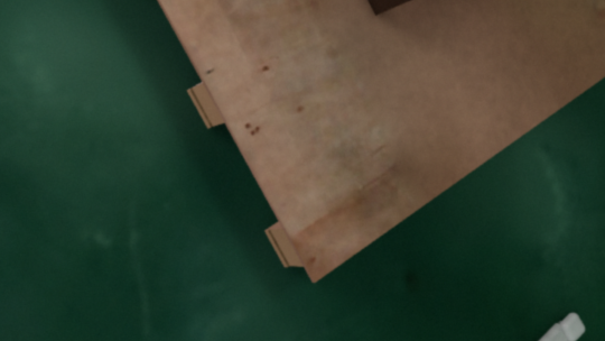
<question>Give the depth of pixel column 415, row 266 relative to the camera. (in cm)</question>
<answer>217 cm</answer>
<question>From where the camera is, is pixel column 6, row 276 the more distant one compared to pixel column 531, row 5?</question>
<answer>nope</answer>
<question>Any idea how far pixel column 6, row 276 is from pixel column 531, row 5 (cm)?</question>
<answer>127 cm</answer>
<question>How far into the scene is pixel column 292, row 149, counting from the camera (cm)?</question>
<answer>188 cm</answer>
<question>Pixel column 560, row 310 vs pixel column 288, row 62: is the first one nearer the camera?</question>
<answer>nope</answer>
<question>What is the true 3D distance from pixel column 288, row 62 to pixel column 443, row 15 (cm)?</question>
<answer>39 cm</answer>
